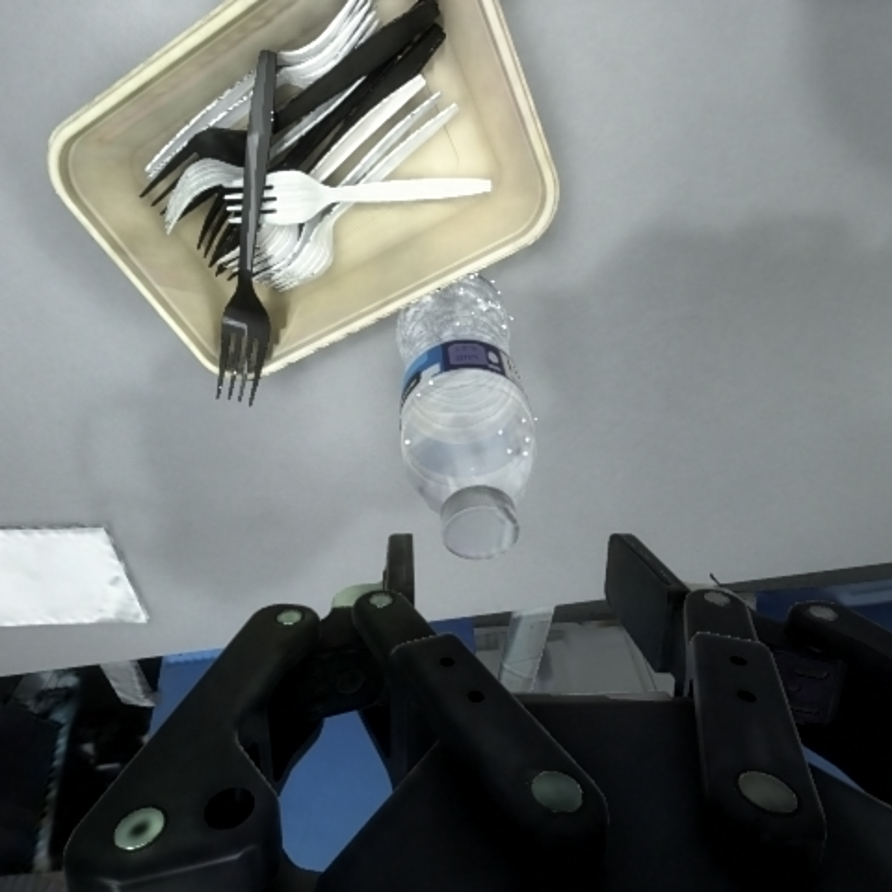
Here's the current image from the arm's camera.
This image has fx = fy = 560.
gap fingertips the clear water bottle near (489, 426) - 6.7cm
forward distance from the jaw tips along the tool axis to the black fork near (246, 307) - 17.6cm
L/R of the white fork near (296, 207) w.r.t. gripper - left
hand-frame displacement to the white plastic fork near (367, 162) - 5.2cm left, 15.0cm up, 17.6cm forward
